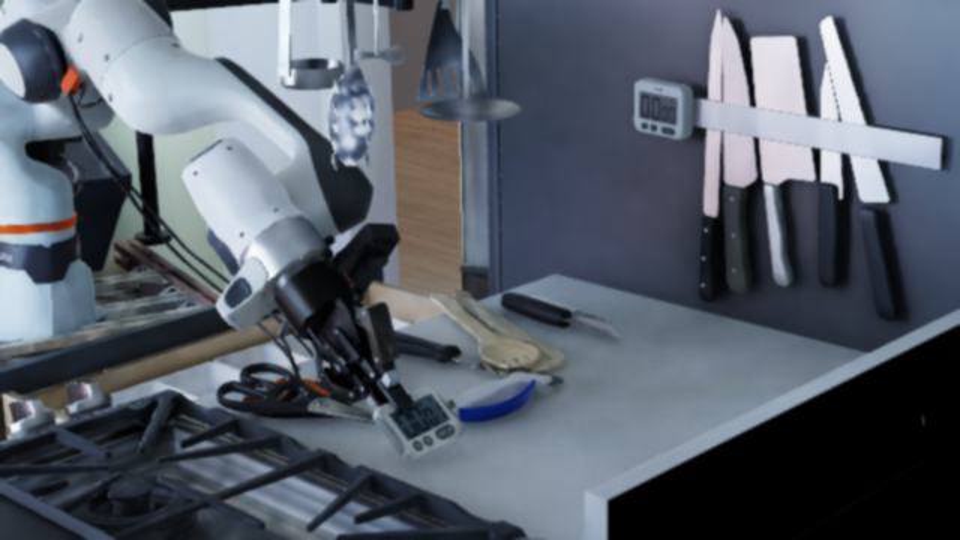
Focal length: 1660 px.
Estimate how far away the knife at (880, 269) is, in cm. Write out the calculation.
Physical size ≈ 13.4 cm
Edge pixels: (869, 207), (890, 322)
Apparent size = √((890 − 869)² + (322 − 207)²) = 117 px
Distance = focal length × physical size / apparent size = 1660 × 13.4 / 117 = 190.1 cm
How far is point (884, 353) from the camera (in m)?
1.639
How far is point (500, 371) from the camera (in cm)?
187.9
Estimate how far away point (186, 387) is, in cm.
223.3
